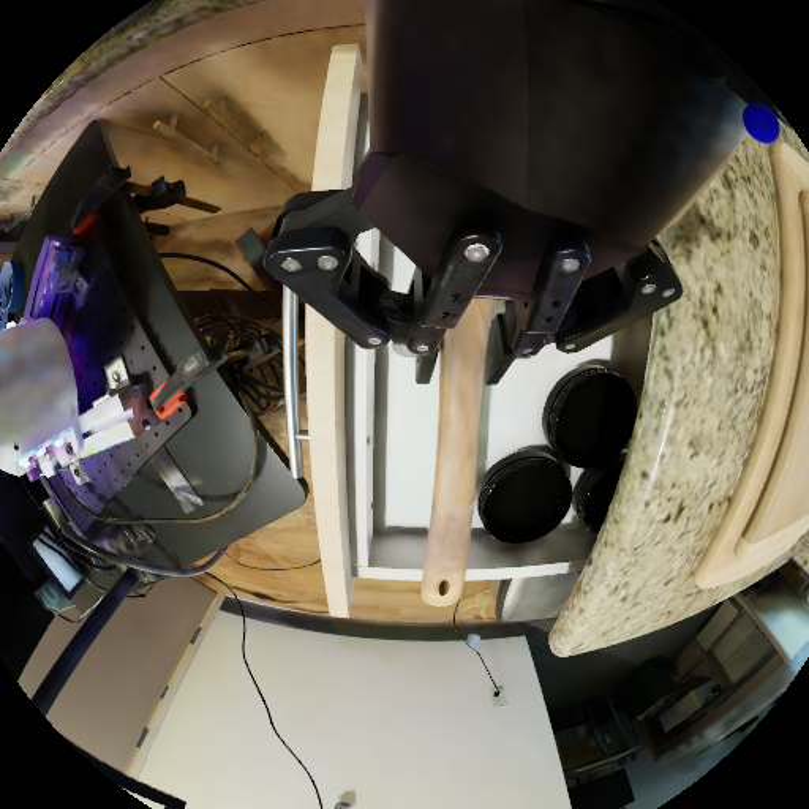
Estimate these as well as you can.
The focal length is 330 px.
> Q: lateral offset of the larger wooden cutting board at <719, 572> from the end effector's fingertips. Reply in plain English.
The horizontal offset in the image from the tool tip to the larger wooden cutting board at <719, 572> is 282 mm to the right.
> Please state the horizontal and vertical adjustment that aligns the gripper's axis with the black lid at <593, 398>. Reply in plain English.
To line the gripper up with the black lid at <593, 398> in its own frame, it should move 156 mm to the right and 21 mm up.
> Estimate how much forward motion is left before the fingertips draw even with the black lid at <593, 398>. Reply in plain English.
The forward distance from the fingertips along the gripper's pointing direction to the black lid at <593, 398> is 101 mm.
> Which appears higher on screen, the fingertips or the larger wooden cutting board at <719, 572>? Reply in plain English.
The fingertips are higher in the photo.
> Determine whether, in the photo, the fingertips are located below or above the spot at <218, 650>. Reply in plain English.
The fingertips appear above the spot at <218, 650> in the photo.
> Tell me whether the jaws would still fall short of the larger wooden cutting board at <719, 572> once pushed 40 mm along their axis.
yes
